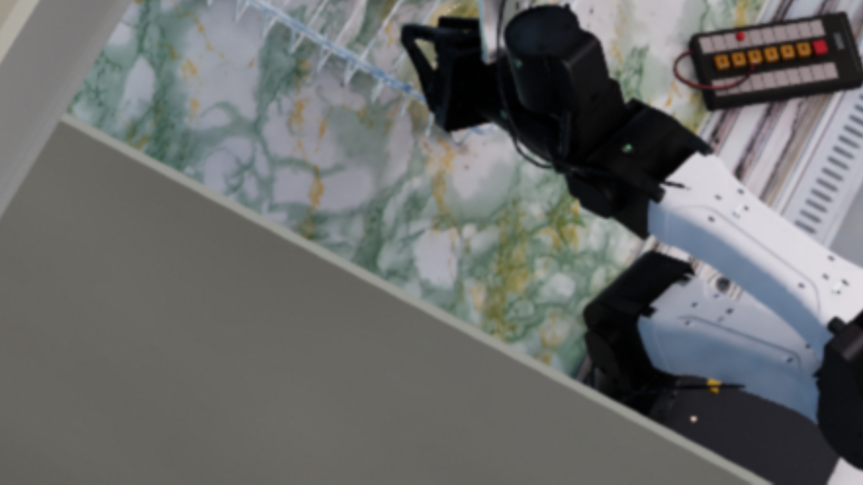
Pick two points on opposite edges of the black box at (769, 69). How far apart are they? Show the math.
Physical span: about 6.6 cm
Opposite edges: (762, 23), (774, 101)
Apparent span = sqrt((774 - 762)^2 + (101 - 23)^2) = 79 px
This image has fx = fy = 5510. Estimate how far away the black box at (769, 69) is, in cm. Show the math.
Depth = focal length * physical span / apparent span = 5510 * 6.6 / 79 = 460.3 cm
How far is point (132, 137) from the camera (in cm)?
430.2
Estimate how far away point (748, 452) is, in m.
4.260
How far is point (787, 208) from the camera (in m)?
4.387
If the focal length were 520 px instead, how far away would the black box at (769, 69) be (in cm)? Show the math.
Depth = focal length * physical span / apparent span = 520 * 6.6 / 79 = 43.4 cm
